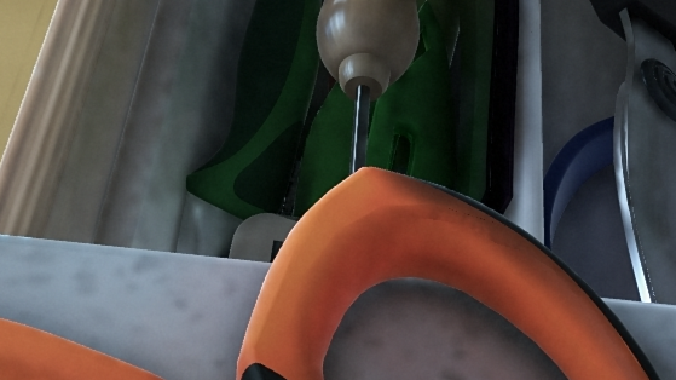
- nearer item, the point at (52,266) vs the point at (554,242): point at (52,266)
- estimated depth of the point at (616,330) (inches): 6.7
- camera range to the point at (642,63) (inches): 15.8
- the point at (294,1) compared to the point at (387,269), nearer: point at (387,269)
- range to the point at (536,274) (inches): 7.0
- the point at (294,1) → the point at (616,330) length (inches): 11.7
